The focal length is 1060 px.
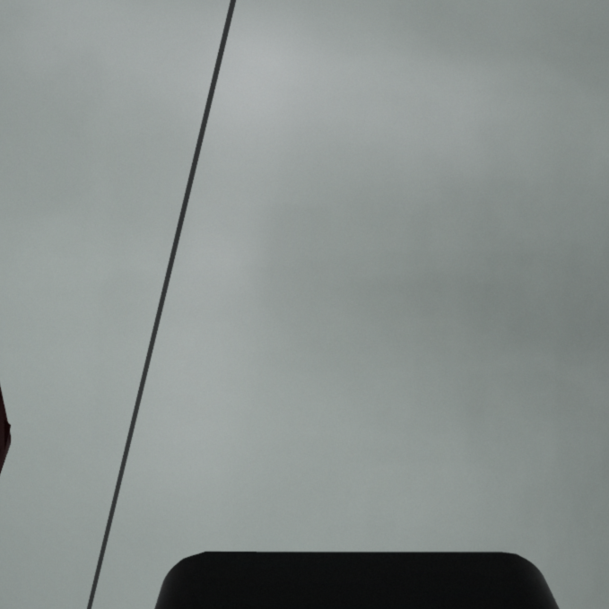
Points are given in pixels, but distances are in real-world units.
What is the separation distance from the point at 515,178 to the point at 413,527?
0.192 m

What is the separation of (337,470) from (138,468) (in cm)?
10.5

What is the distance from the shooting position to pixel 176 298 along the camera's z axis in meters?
0.525

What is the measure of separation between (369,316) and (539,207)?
9.7 centimetres

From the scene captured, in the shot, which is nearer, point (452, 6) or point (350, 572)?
point (350, 572)

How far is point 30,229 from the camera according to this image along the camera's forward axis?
1.708 ft

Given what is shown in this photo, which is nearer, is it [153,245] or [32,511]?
[153,245]

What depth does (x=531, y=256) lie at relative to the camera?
0.501 meters

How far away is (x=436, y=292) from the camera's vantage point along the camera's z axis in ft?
1.678

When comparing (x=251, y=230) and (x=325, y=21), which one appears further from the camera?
(x=251, y=230)

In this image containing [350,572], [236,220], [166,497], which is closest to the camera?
[350,572]

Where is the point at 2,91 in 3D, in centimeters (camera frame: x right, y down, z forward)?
(-14.3, -10.1, 49.9)

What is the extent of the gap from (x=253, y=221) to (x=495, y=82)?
13.1 cm

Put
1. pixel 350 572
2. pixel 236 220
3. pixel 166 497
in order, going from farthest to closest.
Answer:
1. pixel 166 497
2. pixel 236 220
3. pixel 350 572

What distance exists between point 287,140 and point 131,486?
0.671ft

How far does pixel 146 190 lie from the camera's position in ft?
1.667

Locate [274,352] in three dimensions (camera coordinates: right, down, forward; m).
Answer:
(-0.015, 0.024, 0.530)

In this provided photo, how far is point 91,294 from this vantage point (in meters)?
0.529

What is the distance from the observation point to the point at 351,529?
0.560 meters

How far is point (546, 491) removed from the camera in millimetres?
542

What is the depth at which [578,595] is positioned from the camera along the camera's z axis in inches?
22.06

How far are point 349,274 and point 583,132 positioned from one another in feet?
0.421

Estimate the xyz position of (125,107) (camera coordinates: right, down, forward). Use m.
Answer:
(-0.085, -0.093, 0.495)
